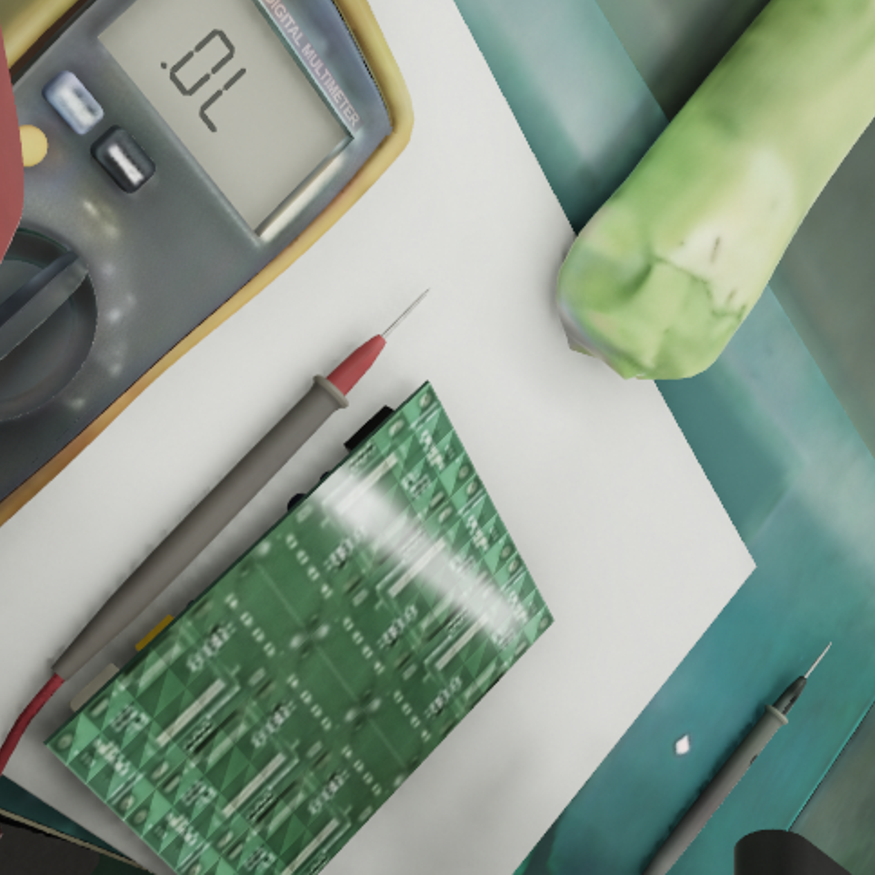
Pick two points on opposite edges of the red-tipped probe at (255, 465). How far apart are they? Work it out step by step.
Physical size ≈ 14.5 cm
Opposite edges: (52, 669), (426, 295)
Size in pixels = √((426 - 52)² + (669 - 295)²) = 529 px
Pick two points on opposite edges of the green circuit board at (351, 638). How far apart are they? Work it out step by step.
Physical size ≈ 14.6 cm
Opposite edges: (139, 838), (494, 504)
Size in pixels = √((494 - 139)² + (838 - 504)²) = 487 px
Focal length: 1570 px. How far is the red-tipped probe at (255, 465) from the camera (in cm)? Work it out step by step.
Distance = focal length · physical size / size in pixels = 1570 · 14.5 / 529 = 43.0 cm
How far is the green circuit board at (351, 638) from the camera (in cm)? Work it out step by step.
Distance = focal length · physical size / size in pixels = 1570 · 14.6 / 487 = 47.1 cm
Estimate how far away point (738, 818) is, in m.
0.747
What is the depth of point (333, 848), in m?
0.513
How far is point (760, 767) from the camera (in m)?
0.744
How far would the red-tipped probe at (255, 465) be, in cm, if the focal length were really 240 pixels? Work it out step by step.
Distance = focal length · physical size / size in pixels = 240 · 14.5 / 529 = 6.6 cm
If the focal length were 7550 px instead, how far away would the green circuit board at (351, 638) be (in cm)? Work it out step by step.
Distance = focal length · physical size / size in pixels = 7550 · 14.6 / 487 = 226.3 cm
